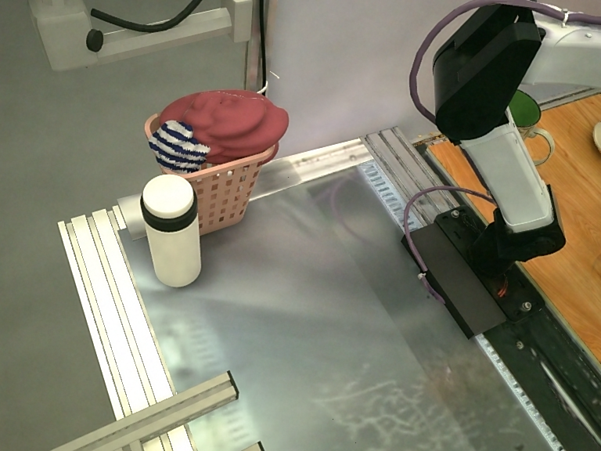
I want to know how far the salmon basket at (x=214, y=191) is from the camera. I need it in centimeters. 65.5 centimeters.
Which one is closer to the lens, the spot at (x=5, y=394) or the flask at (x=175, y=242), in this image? The flask at (x=175, y=242).
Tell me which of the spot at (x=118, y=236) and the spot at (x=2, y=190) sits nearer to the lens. The spot at (x=118, y=236).
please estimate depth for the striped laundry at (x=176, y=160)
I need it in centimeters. 58.2 centimeters.
